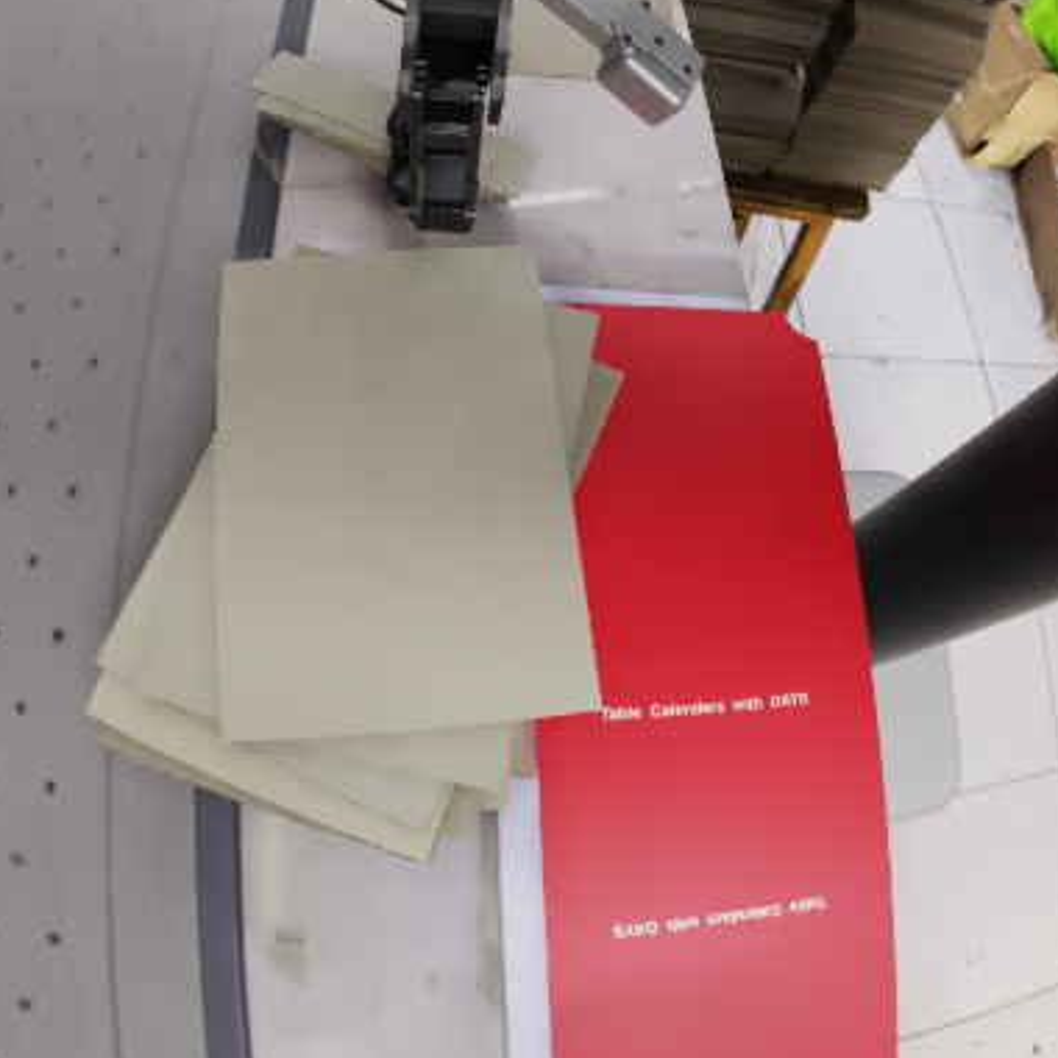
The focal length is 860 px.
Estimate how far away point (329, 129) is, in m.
0.500
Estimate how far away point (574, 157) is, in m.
0.560
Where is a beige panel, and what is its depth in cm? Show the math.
Position in the image: (382, 608)
Endpoints: (214, 503), (567, 479)
Size in pixels = sqrt((567 - 214)**2 + (503 - 479)**2) = 354 px
Actual size ~ 15.8 cm
Distance from the camera = focal length * actual size / size in pixels = 860 * 15.8 / 354 = 38.4 cm
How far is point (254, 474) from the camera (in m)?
0.366
